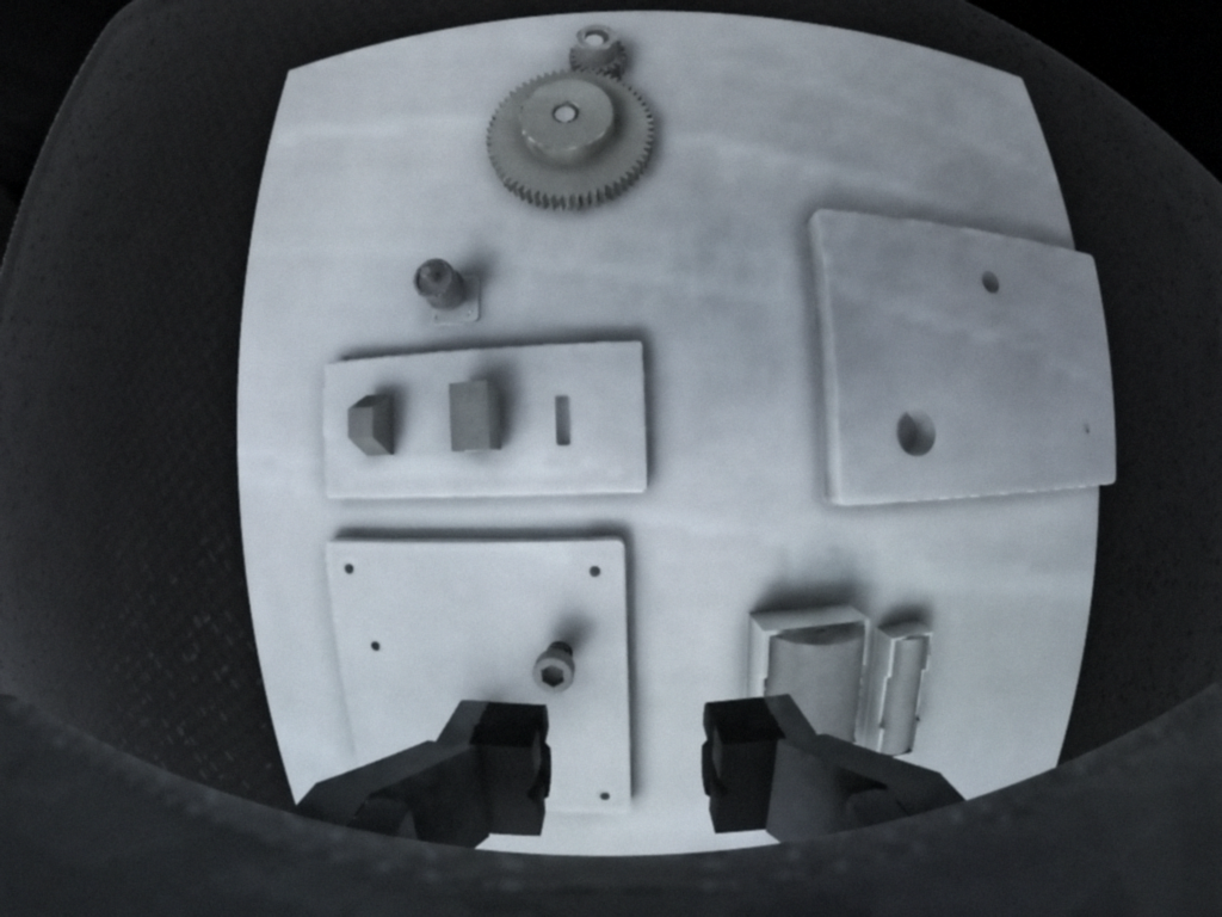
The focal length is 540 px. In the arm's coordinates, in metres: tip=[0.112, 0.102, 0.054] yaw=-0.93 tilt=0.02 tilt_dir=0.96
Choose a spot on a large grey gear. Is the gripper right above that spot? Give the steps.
Large grey gear: at (597, 173)
Going straight down, the gripper lands at: (624, 602)
Offset right in the picture ≈ -0.006 m
Offset up in the picture ≈ 0.149 m
Picture right, in the arm's axes = (cos(yaw), sin(yaw)) = (cos(-0.93), sin(-0.93)) = (0.598, -0.802)
Picture up, in the arm's axes = (-sin(yaw), cos(yaw)) = (0.802, 0.598)
Move = offset right × picture right + offset up × picture up = -0.006 × (0.598, -0.802) + 0.149 × (0.802, 0.598) = (0.116, 0.094) m
Target = tip + move = (0.112, 0.102) + (0.116, 0.094) = (0.228, 0.196) m
Length of the move = √(0.116² + 0.094²) = 0.149 m
Lined up (within 0.02 m)? 0.149 ≥ 0.02, so no
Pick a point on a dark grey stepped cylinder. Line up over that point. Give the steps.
Dark grey stepped cylinder: at (437, 272)
Going straight down, the gripper lands at: (624, 602)
Offset right in the picture ≈ -0.057 m
Offset up in the picture ≈ 0.109 m
Picture right, in the arm's axes = (cos(yaw), sin(yaw)) = (cos(-0.93), sin(-0.93)) = (0.598, -0.802)
Picture up, in the arm's axes = (-sin(yaw), cos(yaw)) = (0.802, 0.598)
Move = offset right × picture right + offset up × picture up = -0.057 × (0.598, -0.802) + 0.109 × (0.802, 0.598) = (0.053, 0.111) m
Target = tip + move = (0.112, 0.102) + (0.053, 0.111) = (0.165, 0.213) m
Length of the move = √(0.053² + 0.111²) = 0.123 m
Lined up to begin with (within 0.02 m)? 0.123 ≥ 0.02, so no
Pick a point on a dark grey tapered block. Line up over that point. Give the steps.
Dark grey tapered block: at (375, 414)
Going straight down, the gripper lands at: (624, 602)
Offset right in the picture ≈ -0.079 m
Offset up in the picture ≈ 0.064 m
Picture right, in the arm's axes = (cos(yaw), sin(yaw)) = (cos(-0.93), sin(-0.93)) = (0.598, -0.802)
Picture up, in the arm's axes = (-sin(yaw), cos(yaw)) = (0.802, 0.598)
Move = offset right × picture right + offset up × picture up = -0.079 × (0.598, -0.802) + 0.064 × (0.802, 0.598) = (0.004, 0.102) m
Target = tip + move = (0.112, 0.102) + (0.004, 0.102) = (0.116, 0.204) m
Length of the move = √(0.004² + 0.102²) = 0.102 m
Lined up to begin with (within 0.02 m)? 0.102 ≥ 0.02, so no
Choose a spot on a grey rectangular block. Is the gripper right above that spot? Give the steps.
Grey rectangular block: at (476, 408)
Going straight down, the gripper lands at: (624, 602)
Offset right in the picture ≈ -0.043 m
Offset up in the picture ≈ 0.064 m
Picture right, in the arm's axes = (cos(yaw), sin(yaw)) = (cos(-0.93), sin(-0.93)) = (0.598, -0.802)
Picture up, in the arm's axes = (-sin(yaw), cos(yaw)) = (0.802, 0.598)
Move = offset right × picture right + offset up × picture up = -0.043 × (0.598, -0.802) + 0.064 × (0.802, 0.598) = (0.026, 0.073) m
Target = tip + move = (0.112, 0.102) + (0.026, 0.073) = (0.138, 0.175) m
Length of the move = √(0.026² + 0.073²) = 0.077 m
Lined up (within 0.02 m)? 0.077 ≥ 0.02, so no
